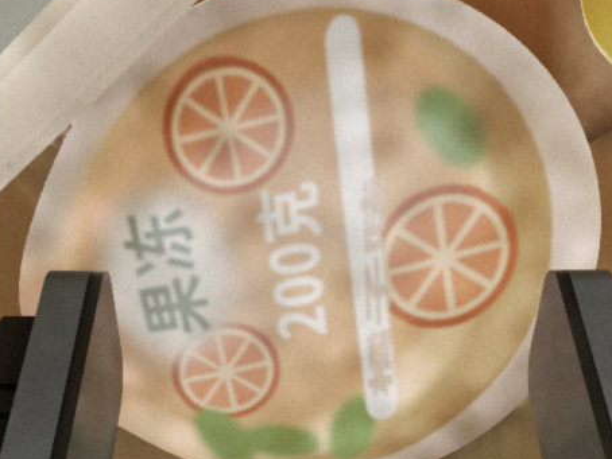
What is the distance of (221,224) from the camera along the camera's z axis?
180mm

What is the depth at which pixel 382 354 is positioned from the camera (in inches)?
7.54

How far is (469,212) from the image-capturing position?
18.3cm

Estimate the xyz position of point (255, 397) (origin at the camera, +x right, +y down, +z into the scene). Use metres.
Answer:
(-0.009, 0.029, 0.193)

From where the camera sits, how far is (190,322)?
18.6 centimetres

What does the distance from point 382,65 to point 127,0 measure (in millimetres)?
132

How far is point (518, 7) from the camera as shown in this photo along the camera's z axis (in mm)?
216

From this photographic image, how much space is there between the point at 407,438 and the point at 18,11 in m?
0.158

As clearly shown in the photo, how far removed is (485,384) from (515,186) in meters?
0.037

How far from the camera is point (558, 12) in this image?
21.7cm

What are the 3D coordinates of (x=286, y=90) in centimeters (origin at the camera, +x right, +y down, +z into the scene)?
(-0.3, -2.1, 17.3)

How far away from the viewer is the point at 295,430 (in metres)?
0.197

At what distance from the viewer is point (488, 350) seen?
0.194 m

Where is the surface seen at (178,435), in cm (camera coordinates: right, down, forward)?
(-2.2, 3.6, 19.7)

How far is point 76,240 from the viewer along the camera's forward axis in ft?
0.595
